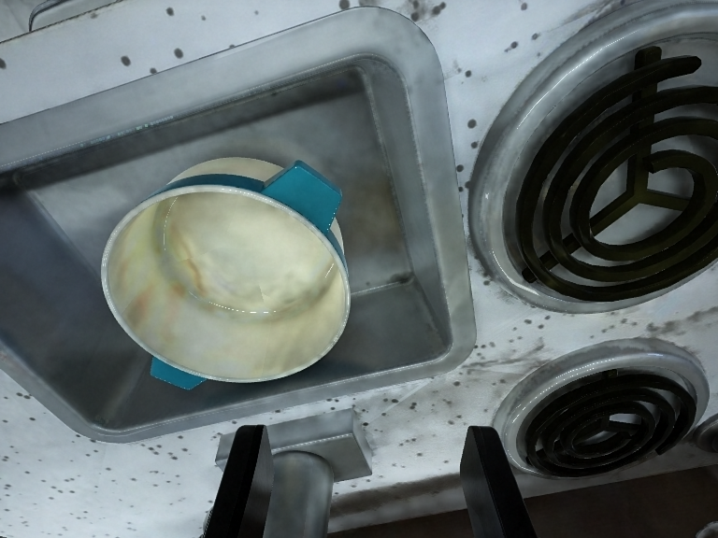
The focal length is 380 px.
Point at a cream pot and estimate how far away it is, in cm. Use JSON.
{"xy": [235, 277], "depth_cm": 25.6}
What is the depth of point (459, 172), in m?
0.16
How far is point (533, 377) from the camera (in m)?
0.23
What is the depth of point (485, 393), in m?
0.24
